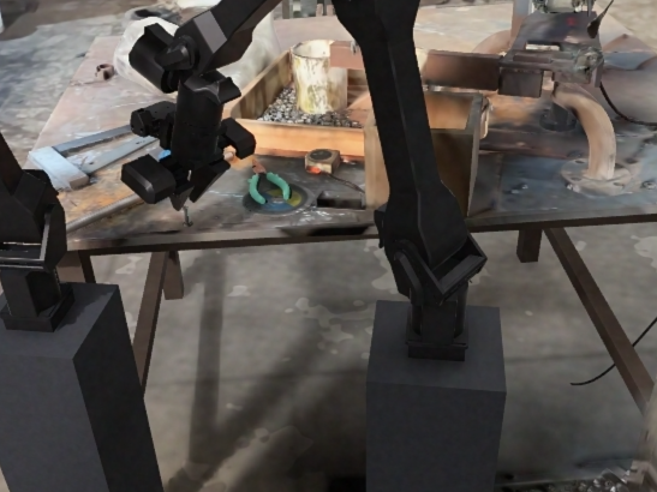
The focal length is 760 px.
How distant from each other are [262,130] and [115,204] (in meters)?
0.269

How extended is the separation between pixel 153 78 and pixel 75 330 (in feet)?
1.022

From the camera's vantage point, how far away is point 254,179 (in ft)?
3.681

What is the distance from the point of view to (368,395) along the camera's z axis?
78.4 cm

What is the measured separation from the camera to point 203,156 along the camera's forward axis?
93.7cm

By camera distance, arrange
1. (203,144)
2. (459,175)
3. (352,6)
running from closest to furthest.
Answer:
(352,6), (203,144), (459,175)

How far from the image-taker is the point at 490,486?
83.3 cm

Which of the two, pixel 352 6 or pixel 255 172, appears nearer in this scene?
pixel 352 6

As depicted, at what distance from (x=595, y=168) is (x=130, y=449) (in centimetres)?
75.2

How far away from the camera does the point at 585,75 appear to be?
101.2 cm

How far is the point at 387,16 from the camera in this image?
656mm

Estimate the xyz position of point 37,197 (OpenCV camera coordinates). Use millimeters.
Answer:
(-310, -52, 798)

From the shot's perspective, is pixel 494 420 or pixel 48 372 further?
pixel 48 372

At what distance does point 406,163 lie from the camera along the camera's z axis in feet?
2.347

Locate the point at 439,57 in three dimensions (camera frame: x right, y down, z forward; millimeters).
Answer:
(156, -268, 1080)

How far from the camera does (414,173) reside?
0.716 metres

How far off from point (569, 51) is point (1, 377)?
0.851 meters
